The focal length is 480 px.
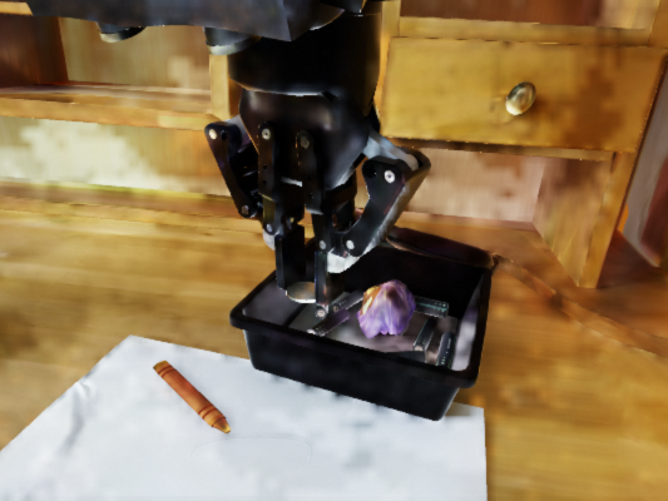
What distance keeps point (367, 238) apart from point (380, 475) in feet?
0.471

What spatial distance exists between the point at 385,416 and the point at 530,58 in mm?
289

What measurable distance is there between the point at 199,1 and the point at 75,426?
0.896ft

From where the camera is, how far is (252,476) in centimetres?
27.4

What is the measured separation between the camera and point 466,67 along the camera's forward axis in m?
0.378

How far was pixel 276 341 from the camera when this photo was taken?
0.333 m

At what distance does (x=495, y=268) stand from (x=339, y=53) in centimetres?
37.1

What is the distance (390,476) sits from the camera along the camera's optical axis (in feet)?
0.921

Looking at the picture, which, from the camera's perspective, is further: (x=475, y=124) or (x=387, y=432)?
(x=475, y=124)

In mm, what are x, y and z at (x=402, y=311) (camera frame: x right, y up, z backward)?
(57, -51, -400)

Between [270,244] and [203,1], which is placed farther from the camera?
[270,244]

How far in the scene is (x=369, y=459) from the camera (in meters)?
0.292

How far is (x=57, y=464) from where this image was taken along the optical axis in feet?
0.909

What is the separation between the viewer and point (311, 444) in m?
0.300

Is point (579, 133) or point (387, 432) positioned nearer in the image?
point (387, 432)

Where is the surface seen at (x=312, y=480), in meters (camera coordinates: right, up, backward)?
(-0.012, -0.131, -0.275)

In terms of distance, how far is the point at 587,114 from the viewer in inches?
14.91
